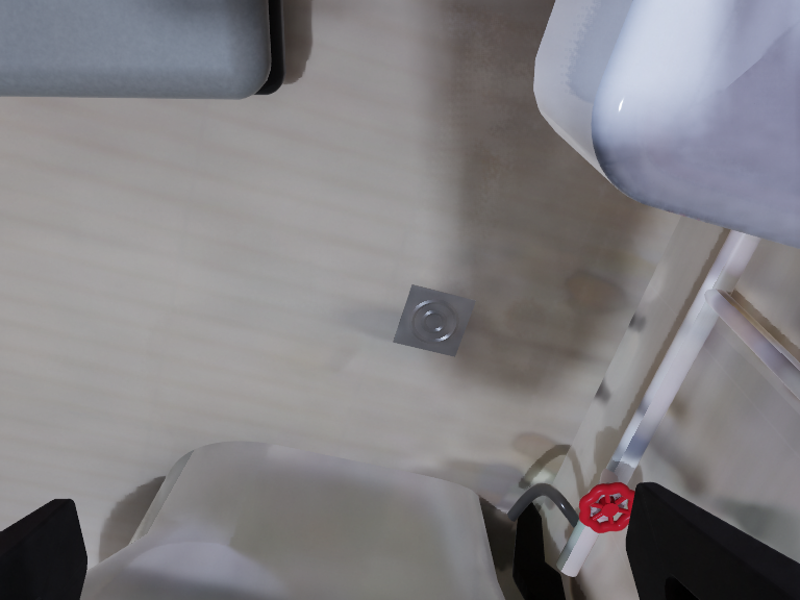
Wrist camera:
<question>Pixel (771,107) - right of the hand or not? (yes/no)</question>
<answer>Yes.</answer>
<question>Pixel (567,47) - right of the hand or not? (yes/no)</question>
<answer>Yes.</answer>
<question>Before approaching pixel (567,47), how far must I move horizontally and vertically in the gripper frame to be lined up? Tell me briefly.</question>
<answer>Move the gripper 2.0 inches right and 2.5 inches up.</answer>
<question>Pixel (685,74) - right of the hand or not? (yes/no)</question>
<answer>Yes.</answer>
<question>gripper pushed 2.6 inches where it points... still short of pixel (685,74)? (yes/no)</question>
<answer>No.</answer>
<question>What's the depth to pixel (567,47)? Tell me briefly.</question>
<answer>That's 6.5 inches.</answer>
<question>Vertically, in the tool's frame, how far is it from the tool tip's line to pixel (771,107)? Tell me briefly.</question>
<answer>Estimate: 2.2 inches up.</answer>
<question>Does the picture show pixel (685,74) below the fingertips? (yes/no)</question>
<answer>No.</answer>
